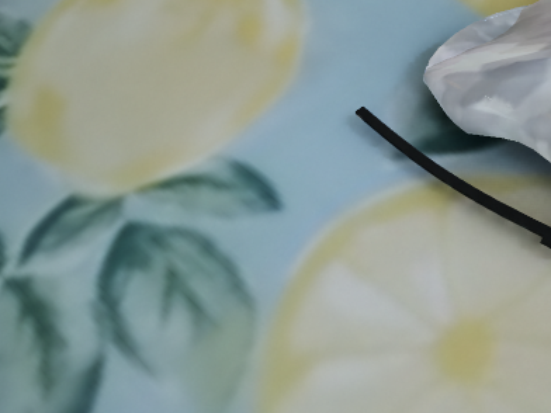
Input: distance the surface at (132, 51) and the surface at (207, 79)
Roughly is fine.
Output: distance from the surface at (132, 51) to the surface at (207, 79) is roughly 2 centimetres
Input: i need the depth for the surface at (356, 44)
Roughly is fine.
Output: In this image, the depth of the surface at (356, 44) is roughly 16 centimetres.
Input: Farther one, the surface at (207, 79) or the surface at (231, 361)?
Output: Between the surface at (207, 79) and the surface at (231, 361), the one lying at greater depth is the surface at (207, 79).
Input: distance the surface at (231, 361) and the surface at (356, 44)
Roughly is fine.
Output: The distance of the surface at (231, 361) from the surface at (356, 44) is about 8 centimetres.
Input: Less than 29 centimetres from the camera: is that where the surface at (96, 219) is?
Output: yes
